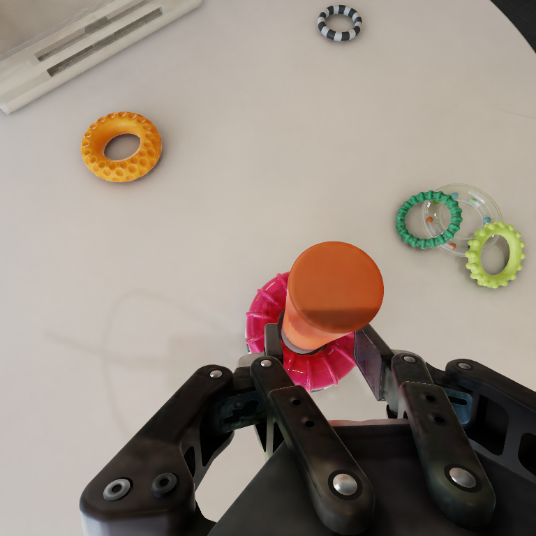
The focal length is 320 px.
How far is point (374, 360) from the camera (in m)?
0.14
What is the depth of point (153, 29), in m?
0.43
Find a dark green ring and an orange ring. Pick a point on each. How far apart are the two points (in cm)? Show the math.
Dark green ring: pixel (438, 239), depth ≈ 32.1 cm
Orange ring: pixel (89, 149), depth ≈ 34.9 cm
Gap in the image plane ≈ 38.2 cm
Depth gap = 34.9 - 32.1 = 2.8 cm
Total distance = √(gap in the image plane² + depth gap²) = √(38.2² + 2.8²) = 38.3 cm
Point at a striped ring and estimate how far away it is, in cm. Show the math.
Pixel: (331, 11)
Opposite edges: (317, 23), (362, 23)
Span in pixels = 362 - 317 = 45 px
True span ≈ 6.0 cm
Depth = focal length · true span / span in pixels = 320 · 6.0 / 45 = 42.7 cm
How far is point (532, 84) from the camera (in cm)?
41.3
